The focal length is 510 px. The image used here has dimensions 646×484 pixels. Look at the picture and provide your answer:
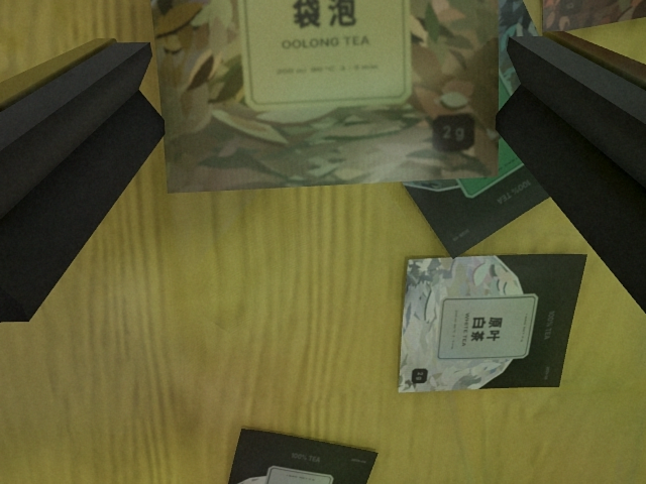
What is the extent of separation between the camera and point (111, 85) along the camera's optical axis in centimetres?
8.9

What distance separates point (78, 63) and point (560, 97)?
8.6cm

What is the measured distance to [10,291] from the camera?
0.062 meters

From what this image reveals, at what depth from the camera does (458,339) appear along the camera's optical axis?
25.8cm

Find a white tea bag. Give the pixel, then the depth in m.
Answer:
(482,311), 0.252 m

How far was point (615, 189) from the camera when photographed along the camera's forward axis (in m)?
0.075

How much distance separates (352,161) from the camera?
0.392ft

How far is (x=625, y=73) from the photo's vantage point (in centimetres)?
8.0

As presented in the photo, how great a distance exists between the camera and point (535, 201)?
0.766 ft

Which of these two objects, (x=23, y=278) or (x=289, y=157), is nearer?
(x=23, y=278)

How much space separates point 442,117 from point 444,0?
0.083 ft

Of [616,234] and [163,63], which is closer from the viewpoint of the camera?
[616,234]

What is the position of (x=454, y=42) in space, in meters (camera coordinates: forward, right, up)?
(0.115, 0.030, 0.045)

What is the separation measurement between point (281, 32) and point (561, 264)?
192 mm

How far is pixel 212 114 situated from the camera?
0.385ft

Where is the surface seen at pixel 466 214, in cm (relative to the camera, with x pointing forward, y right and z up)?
(23.3, 6.6, 1.3)

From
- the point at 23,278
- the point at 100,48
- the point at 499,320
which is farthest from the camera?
the point at 499,320

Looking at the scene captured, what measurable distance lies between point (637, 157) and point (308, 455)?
0.854ft
